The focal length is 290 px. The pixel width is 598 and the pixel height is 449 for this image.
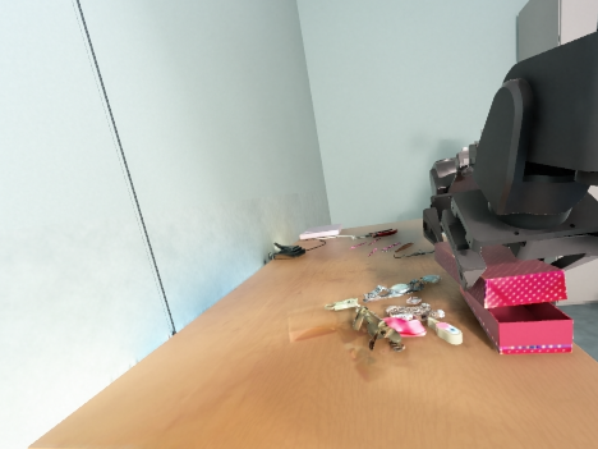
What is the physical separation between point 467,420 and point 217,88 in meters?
0.932

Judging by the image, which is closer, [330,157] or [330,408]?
[330,408]

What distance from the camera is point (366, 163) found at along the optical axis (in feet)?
7.394

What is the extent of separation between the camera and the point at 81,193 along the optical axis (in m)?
0.451

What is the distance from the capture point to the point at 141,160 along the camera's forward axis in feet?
1.868

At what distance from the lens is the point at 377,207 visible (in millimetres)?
2271

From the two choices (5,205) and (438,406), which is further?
(5,205)

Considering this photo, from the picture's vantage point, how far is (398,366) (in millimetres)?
281

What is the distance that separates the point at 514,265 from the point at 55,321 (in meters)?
0.524

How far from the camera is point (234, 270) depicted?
80.6 centimetres

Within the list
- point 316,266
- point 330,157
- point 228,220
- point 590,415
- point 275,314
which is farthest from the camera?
point 330,157

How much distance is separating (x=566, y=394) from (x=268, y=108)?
51.02 inches

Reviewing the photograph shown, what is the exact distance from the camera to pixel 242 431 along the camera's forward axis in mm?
240

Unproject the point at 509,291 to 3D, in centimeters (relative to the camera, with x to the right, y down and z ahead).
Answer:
(18.9, 6.0, 23.9)

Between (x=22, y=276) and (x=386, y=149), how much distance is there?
216.8 cm

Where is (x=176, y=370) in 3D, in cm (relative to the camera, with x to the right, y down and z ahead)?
(-14.9, 18.4, 36.9)

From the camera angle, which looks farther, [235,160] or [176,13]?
[235,160]

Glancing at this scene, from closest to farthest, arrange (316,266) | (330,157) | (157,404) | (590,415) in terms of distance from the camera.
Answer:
(590,415) < (157,404) < (316,266) < (330,157)

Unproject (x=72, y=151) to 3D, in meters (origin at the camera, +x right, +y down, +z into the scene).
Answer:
(-0.304, -0.094, 0.453)

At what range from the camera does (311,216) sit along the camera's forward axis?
174.0 centimetres

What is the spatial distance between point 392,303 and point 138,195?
1.525ft

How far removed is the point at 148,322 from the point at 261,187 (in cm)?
65.3

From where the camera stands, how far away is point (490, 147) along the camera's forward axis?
0.205 metres
